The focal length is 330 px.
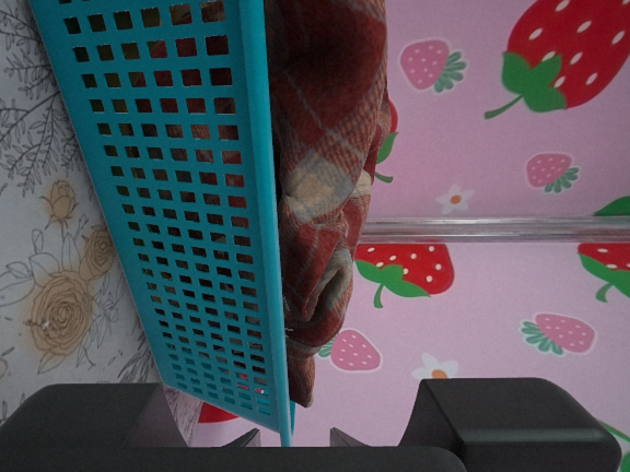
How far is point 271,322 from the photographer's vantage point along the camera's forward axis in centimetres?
16.6

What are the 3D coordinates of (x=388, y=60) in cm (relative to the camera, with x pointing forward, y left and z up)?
(48.7, -10.2, 25.2)

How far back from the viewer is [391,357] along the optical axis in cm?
45.3

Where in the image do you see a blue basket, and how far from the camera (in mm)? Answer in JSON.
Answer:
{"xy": [256, 89], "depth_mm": 113}

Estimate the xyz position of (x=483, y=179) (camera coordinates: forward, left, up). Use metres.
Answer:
(0.604, -0.287, 0.097)

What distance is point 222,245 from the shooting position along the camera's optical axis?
16.5 centimetres

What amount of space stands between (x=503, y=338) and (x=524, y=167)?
0.954ft

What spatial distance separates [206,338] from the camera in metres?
0.206

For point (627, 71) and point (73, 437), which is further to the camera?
point (627, 71)

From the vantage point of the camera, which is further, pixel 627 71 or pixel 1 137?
pixel 627 71

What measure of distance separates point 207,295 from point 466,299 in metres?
0.449

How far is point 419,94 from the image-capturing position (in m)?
0.516

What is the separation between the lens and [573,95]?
1.717ft

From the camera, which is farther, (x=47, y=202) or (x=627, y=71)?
(x=627, y=71)

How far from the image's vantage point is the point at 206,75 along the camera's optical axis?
0.412ft

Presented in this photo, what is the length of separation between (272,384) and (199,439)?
0.228 metres

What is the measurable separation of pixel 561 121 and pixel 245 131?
0.590 metres

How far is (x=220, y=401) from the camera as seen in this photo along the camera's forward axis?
0.781 ft
